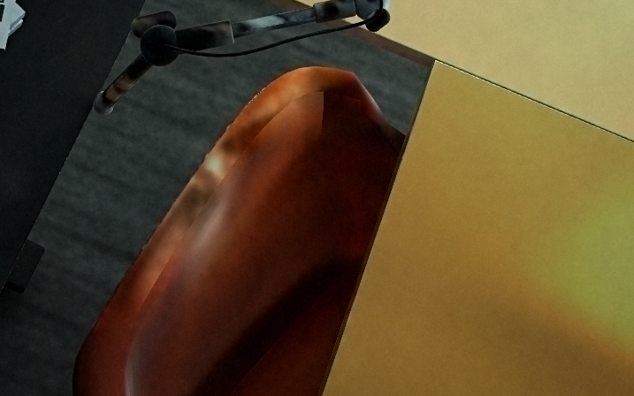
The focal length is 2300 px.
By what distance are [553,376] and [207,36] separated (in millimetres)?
560

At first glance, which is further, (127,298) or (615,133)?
(615,133)

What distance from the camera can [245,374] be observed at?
285.2 cm

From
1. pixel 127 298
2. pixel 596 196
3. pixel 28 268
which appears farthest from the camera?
pixel 28 268

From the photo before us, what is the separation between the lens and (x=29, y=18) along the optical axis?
8.190 feet

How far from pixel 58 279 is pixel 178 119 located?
305 mm

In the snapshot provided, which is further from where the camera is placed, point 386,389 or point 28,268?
point 28,268

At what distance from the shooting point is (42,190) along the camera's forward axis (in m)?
2.44

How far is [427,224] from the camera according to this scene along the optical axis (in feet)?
8.36

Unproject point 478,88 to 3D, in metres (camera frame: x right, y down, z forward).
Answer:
(0.184, -0.124, 2.620)

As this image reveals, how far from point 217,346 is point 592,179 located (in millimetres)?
491

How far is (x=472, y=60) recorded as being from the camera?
8.630ft

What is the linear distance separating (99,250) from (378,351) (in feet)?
2.78

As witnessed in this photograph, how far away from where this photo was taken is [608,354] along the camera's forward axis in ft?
8.36

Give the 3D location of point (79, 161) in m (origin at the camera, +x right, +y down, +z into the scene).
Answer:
(-0.339, -0.052, 3.276)

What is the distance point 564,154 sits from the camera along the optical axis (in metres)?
2.62

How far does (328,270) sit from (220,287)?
0.25 meters

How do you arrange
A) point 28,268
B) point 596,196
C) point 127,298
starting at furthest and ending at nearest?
point 28,268 → point 596,196 → point 127,298

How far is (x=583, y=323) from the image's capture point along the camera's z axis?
8.379 ft

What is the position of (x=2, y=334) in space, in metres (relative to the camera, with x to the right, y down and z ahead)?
(-0.433, 0.188, 3.163)

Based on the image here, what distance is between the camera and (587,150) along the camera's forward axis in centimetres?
262.8

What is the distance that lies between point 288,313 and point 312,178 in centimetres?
26.0
